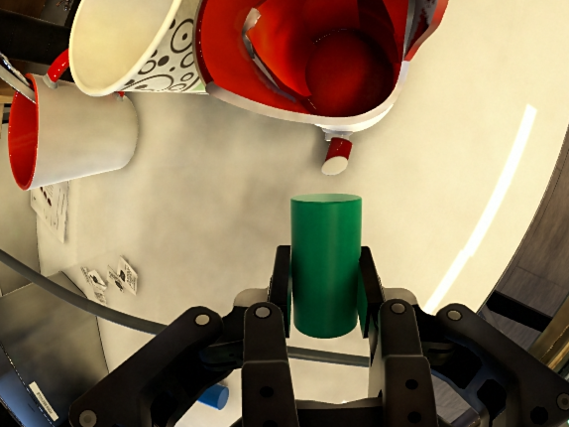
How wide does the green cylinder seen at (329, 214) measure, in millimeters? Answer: Just about 27 mm.
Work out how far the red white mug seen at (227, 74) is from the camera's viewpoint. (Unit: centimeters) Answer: That's 9.8 cm.
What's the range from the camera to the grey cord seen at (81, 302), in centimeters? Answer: Approximately 11.5 cm.
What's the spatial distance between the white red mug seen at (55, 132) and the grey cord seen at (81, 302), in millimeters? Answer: About 115 mm, straight-line.
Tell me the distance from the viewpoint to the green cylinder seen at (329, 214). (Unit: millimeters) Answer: About 100 mm.
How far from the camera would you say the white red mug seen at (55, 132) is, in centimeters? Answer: Around 13.2 cm.
